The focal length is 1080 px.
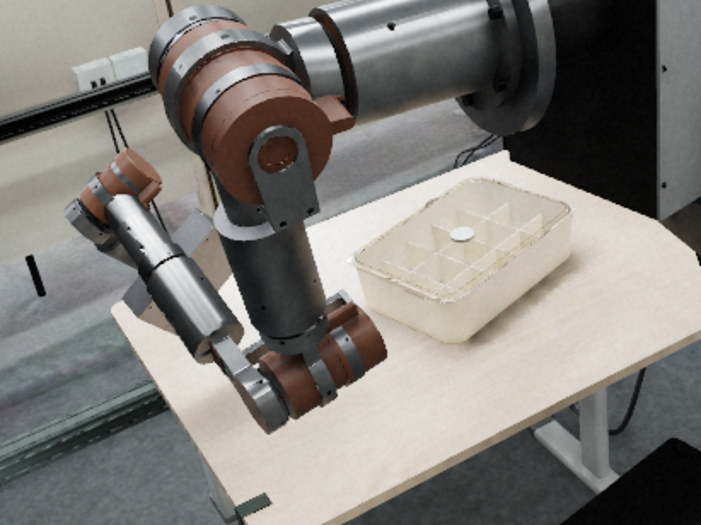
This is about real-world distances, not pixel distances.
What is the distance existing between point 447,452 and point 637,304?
37.7 centimetres

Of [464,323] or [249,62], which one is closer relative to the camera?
[249,62]

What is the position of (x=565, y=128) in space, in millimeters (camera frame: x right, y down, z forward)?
(189, -117, 934)

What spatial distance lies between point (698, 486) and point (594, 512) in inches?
6.05

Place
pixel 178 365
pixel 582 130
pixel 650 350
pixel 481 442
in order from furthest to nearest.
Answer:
1. pixel 178 365
2. pixel 650 350
3. pixel 481 442
4. pixel 582 130

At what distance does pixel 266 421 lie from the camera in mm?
1021

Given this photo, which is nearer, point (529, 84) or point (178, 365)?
point (529, 84)

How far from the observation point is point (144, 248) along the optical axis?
44.37 inches

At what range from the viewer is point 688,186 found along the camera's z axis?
2.945 feet

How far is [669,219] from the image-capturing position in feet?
3.248

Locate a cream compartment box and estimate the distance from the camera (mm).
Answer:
[515, 280], 1512 mm

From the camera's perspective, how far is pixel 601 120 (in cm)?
89.3

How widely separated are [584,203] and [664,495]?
18.72 inches

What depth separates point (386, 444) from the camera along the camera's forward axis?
4.346ft

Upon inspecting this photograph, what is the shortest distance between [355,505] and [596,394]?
813mm

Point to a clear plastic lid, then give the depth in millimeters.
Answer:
(457,242), 1538 millimeters

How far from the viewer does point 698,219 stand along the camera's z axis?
37.81 inches

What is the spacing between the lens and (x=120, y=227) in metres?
1.148

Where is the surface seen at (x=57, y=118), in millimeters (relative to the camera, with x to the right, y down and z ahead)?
(-551, -272, 2030)
